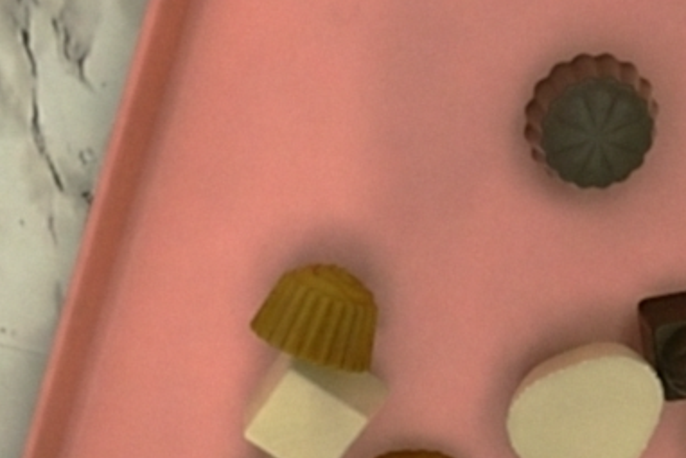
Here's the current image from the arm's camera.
Does the dark round chocolate at [573, 123] measure wider than 6 centimeters across? Answer: no
the light brown chocolate at [318, 302] how wide
I need it in cm. Answer: approx. 2.5 centimeters
In this picture, how far from the camera is the white oval chocolate at [564, 435]? I need it in cm. Answer: approx. 20.6 centimeters
